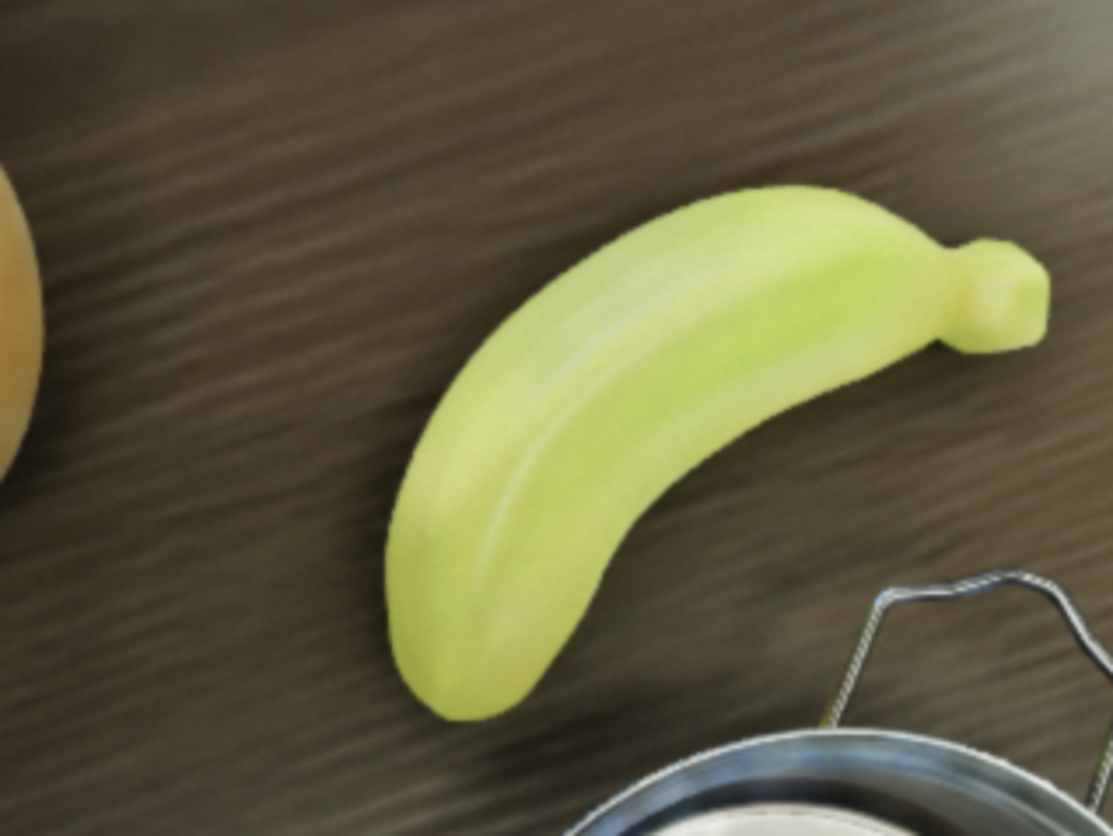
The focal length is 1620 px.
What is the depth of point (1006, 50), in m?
0.224
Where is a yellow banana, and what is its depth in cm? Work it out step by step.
Location: (519, 578)
Opposite edges: (387, 594), (916, 227)
Span in pixels = √((916 - 387)² + (594 - 227)²) = 644 px
Physical span ≈ 7.7 cm
Depth = focal length × physical span / span in pixels = 1620 × 7.7 / 644 = 19.4 cm
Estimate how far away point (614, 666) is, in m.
0.212
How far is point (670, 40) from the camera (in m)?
0.218
